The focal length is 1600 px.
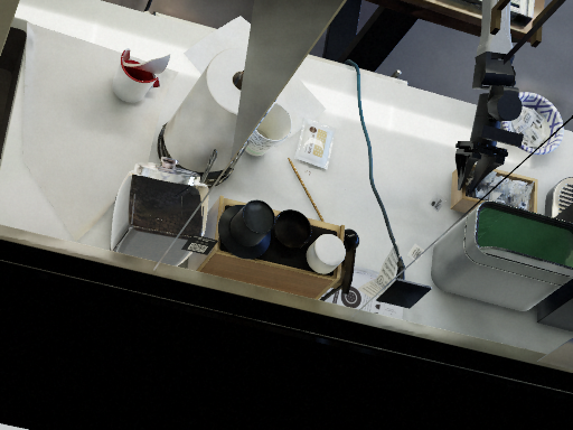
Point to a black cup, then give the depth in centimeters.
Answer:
(249, 224), 293.9 centimeters

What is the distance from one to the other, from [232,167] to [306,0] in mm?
897

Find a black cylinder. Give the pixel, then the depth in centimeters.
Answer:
[287, 231], 304.9 centimeters

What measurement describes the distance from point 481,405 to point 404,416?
0.193 m

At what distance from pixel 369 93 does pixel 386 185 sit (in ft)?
0.711

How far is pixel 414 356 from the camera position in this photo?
3260mm

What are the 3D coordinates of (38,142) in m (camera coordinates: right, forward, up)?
(-0.492, 3.165, 0.143)

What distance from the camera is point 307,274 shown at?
3.045m

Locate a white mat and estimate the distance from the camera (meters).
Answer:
[74, 156], 3.179 meters

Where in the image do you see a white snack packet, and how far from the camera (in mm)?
[309,148], 3353 mm

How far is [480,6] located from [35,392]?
136.6cm

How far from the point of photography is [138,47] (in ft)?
10.903

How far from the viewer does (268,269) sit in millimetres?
3040

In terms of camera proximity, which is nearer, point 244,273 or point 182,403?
point 244,273

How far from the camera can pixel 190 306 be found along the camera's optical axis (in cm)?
314.4

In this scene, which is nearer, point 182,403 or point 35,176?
point 35,176

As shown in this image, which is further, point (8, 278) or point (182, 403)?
point (182, 403)

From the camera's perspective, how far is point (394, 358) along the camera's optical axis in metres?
3.133

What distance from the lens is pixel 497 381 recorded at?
3.190m

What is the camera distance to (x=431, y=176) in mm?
3440

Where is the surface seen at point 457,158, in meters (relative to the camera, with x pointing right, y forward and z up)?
(0.362, 3.383, 0.120)

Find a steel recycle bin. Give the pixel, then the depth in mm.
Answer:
(479, 256), 3174 mm
